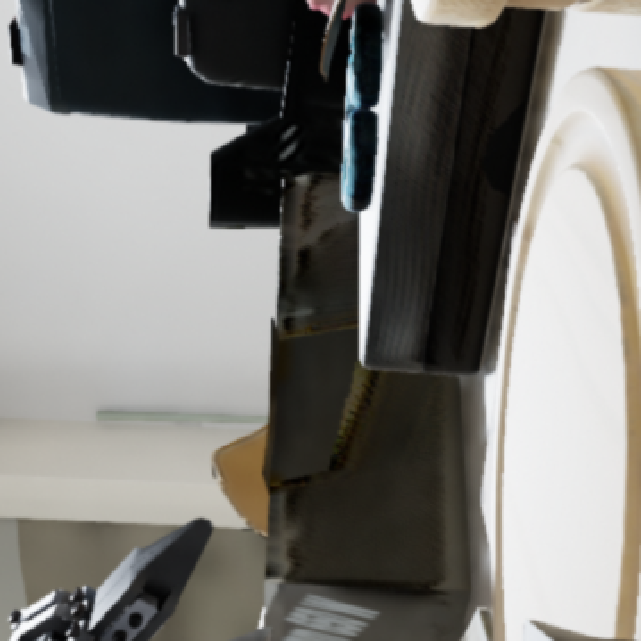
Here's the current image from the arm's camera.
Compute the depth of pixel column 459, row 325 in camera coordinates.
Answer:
Depth: 60.1 centimetres.
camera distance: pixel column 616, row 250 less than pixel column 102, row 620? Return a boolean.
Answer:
True
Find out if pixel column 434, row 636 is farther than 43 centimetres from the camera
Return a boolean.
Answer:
True
